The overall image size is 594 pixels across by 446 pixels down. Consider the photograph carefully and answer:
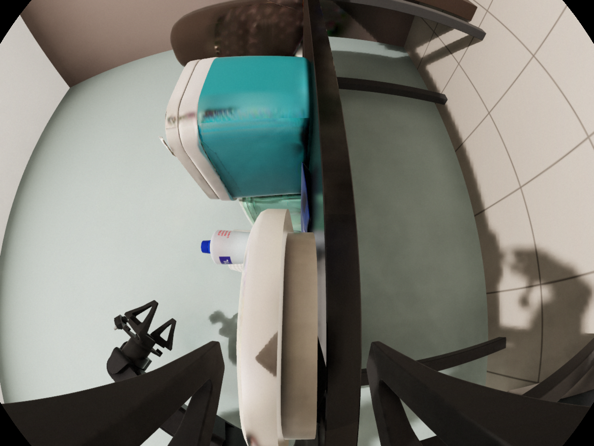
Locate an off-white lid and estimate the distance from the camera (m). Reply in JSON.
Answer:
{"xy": [280, 385], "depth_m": 0.093}

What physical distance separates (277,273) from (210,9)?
2.838 ft

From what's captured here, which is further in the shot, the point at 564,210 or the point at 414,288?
the point at 414,288

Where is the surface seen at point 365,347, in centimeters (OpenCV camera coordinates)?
(20.7, 37.3, 63.2)

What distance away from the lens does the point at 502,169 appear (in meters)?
0.601

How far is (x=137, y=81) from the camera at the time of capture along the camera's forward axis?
1060mm

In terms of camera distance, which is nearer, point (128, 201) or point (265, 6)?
point (265, 6)

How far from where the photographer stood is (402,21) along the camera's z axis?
0.995 metres

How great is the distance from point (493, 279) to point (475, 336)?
0.215 m

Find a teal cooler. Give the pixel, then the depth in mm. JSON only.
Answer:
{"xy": [220, 125], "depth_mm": 250}

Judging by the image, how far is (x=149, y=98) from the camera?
99.0 cm

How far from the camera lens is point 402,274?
0.706 metres

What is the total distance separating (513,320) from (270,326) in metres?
0.882

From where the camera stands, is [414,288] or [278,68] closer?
[278,68]

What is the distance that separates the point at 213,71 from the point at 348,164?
0.223m

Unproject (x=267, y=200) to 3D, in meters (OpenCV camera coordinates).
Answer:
(-0.062, -0.046, 0.490)

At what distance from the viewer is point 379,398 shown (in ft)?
0.197

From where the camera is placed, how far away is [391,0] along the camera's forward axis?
48.9cm

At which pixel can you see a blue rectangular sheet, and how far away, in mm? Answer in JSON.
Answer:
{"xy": [306, 191], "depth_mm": 300}

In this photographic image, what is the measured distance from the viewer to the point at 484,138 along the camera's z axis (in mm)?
676
